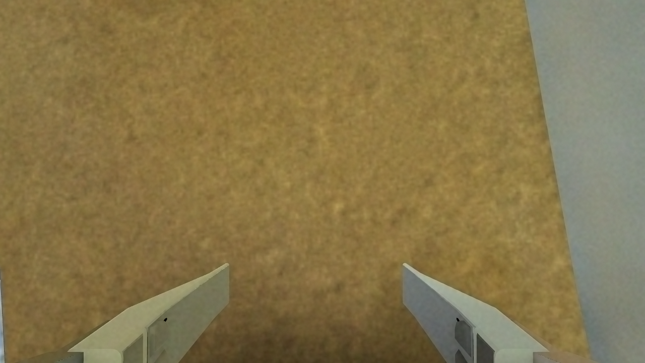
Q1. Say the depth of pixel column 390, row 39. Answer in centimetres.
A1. 24.5 cm

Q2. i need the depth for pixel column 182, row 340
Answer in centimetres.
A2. 8.7 cm

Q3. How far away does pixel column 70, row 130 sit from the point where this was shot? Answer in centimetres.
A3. 23.9 cm

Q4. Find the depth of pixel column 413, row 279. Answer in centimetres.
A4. 11.4 cm

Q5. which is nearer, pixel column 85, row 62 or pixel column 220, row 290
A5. Pixel column 220, row 290

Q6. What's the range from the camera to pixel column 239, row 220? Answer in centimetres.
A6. 23.4 cm

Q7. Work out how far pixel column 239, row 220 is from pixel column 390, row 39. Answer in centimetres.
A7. 20.4 cm

